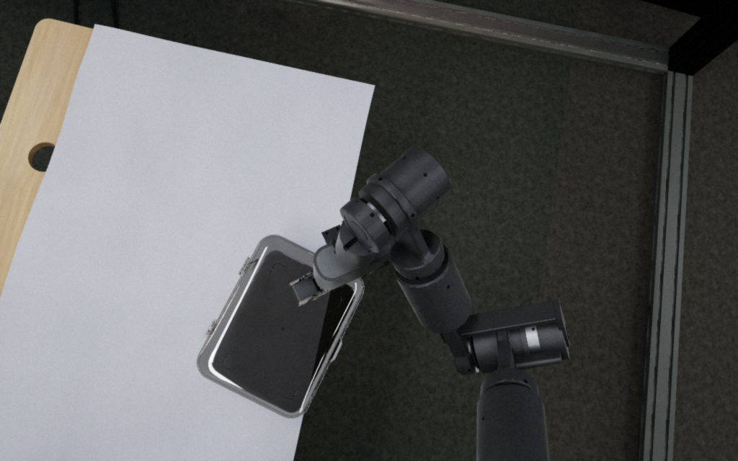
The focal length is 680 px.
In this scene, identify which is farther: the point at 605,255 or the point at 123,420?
the point at 605,255

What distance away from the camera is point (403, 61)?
1992 mm

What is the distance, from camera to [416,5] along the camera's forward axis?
2.00m

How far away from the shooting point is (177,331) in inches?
42.45

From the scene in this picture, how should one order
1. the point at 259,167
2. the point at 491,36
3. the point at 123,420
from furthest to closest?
the point at 491,36
the point at 259,167
the point at 123,420

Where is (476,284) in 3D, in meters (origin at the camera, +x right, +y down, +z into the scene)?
(0.291, 0.148, 1.856)

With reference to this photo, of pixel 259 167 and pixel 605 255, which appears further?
pixel 605 255

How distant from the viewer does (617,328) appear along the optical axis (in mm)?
1871

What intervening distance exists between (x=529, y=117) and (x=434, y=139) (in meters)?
0.29

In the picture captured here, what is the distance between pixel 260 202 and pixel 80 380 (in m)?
0.39

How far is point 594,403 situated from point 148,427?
122.8 cm

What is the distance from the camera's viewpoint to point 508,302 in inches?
72.97

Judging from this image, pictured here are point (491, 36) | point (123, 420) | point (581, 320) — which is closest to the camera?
point (123, 420)

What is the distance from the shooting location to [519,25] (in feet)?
6.61

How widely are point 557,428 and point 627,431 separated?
0.19 metres

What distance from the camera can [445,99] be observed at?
197.8cm

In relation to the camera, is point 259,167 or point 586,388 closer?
point 259,167

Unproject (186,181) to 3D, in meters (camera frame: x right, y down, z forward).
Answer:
(-0.304, -0.082, 1.135)

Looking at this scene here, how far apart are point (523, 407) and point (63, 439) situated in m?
0.71

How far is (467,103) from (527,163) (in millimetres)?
246

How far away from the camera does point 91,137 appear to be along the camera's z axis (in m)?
1.14

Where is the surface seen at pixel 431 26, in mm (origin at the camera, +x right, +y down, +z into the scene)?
(183, -598, 1996)

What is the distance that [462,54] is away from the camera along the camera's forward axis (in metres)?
2.02
